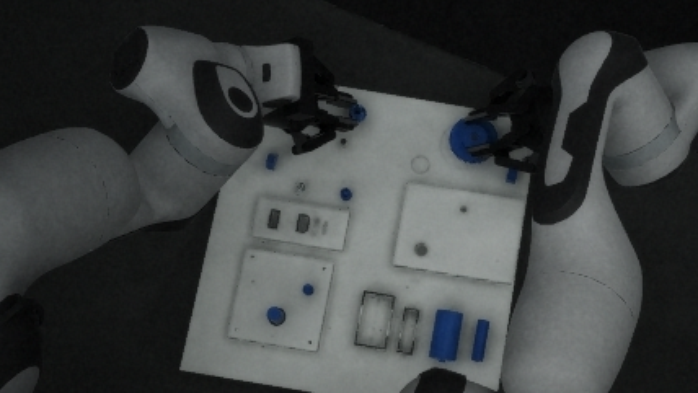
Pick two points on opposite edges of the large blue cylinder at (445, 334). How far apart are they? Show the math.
True size ≈ 6.1 cm
Endpoints: (441, 361), (450, 311)
Size in pixels = √((450 − 441)² + (361 − 311)²) = 51 px
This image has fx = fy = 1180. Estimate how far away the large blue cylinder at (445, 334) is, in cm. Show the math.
Distance = focal length × true size / size in pixels = 1180 × 6.1 / 51 = 141.1 cm
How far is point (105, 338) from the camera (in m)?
1.441
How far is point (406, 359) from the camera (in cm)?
144.5
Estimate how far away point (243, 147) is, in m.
1.219
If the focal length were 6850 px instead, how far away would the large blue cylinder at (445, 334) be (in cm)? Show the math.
Distance = focal length × true size / size in pixels = 6850 × 6.1 / 51 = 819.3 cm
